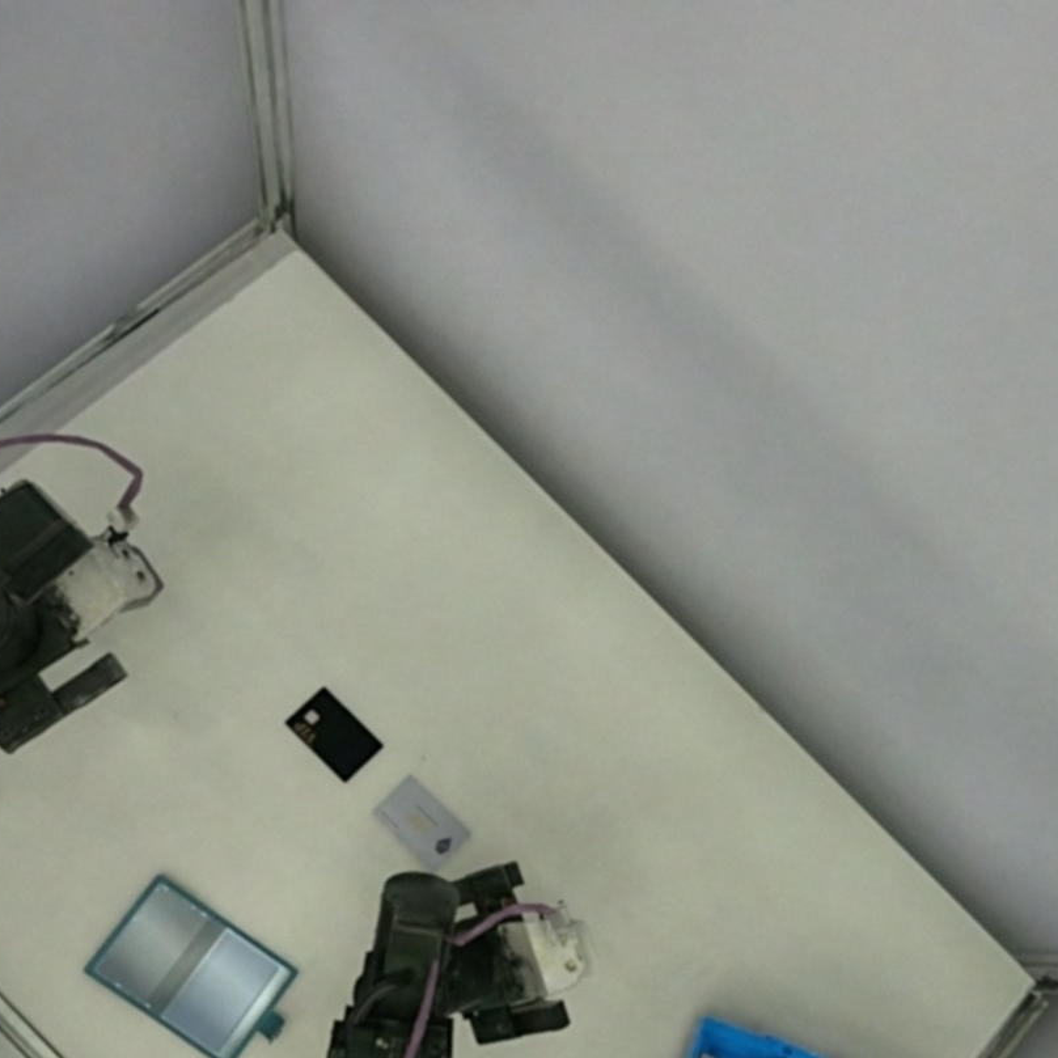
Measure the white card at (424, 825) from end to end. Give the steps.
Real span ~ 8.6 cm
Opposite edges: (390, 792), (453, 853)
Apparent span = sqrt((453 - 390)**2 + (853 - 792)**2) = 88 px
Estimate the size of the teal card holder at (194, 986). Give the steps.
Real span ~ 18.3 cm
Opposite edges: (120, 921), (281, 1033)
Apparent span = sqrt((281 - 120)**2 + (1033 - 921)**2) = 196 px
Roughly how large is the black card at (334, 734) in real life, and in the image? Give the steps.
Real span ~ 8.5 cm
Opposite edges: (303, 703), (365, 765)
Apparent span = sqrt((365 - 303)**2 + (765 - 703)**2) = 88 px
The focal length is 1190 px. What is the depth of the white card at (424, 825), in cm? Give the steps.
Depth = focal length * real span / apparent span = 1190 * 8.6 / 88 = 116.3 cm
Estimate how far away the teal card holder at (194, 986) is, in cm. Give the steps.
Depth = focal length * real span / apparent span = 1190 * 18.3 / 196 = 111.1 cm
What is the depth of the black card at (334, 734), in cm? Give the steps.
Depth = focal length * real span / apparent span = 1190 * 8.5 / 88 = 114.9 cm
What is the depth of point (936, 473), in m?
0.866
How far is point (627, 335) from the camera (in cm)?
103.6
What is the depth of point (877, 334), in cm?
80.6
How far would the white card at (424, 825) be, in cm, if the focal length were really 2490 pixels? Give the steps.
Depth = focal length * real span / apparent span = 2490 * 8.6 / 88 = 243.3 cm
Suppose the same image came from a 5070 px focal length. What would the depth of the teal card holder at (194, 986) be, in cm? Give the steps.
Depth = focal length * real span / apparent span = 5070 * 18.3 / 196 = 473.4 cm
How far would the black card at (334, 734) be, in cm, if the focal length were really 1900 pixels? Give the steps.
Depth = focal length * real span / apparent span = 1900 * 8.5 / 88 = 183.5 cm
